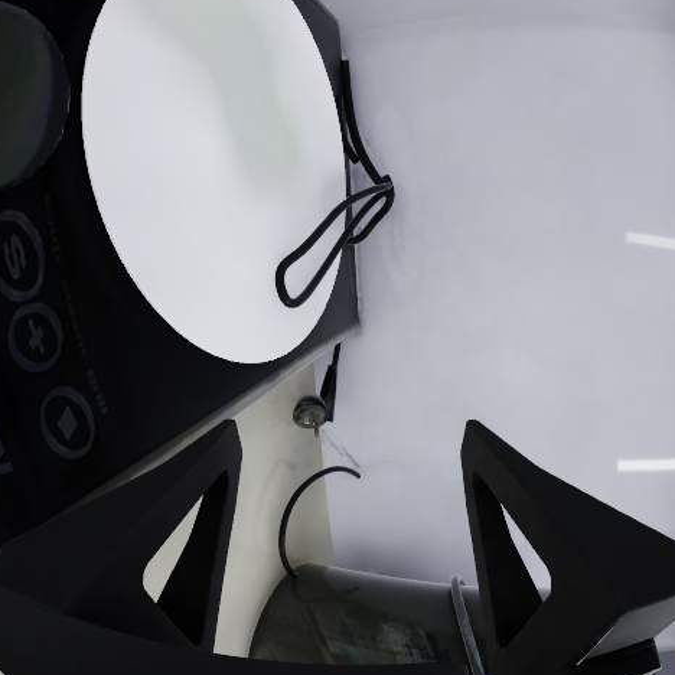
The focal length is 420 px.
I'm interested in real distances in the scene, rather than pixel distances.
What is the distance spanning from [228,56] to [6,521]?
10.12 inches

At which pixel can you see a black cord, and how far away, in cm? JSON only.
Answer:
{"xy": [309, 481], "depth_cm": 40.4}

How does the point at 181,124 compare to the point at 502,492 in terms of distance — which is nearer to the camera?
the point at 502,492

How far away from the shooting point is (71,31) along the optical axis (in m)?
0.114

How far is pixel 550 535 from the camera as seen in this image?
60 mm

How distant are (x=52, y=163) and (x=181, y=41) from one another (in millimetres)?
103

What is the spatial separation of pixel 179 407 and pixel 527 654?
0.179 metres

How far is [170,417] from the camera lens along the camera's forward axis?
0.190 metres

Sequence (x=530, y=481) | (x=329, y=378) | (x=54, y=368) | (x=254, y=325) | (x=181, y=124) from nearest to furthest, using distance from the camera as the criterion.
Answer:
(x=530, y=481) < (x=54, y=368) < (x=181, y=124) < (x=254, y=325) < (x=329, y=378)

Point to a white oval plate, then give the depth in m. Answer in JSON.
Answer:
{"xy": [208, 31], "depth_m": 0.188}

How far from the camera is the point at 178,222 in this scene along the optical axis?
0.616 feet

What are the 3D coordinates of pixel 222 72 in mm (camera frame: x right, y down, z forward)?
(-69, -153, 206)

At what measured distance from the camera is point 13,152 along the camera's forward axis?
10.3 cm

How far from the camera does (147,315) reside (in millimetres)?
176

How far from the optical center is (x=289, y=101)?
28.1 centimetres

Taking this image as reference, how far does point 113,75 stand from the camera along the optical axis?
133mm

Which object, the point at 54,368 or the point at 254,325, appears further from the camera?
the point at 254,325

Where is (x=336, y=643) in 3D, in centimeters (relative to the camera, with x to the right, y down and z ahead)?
(-0.4, 27.3, 30.7)
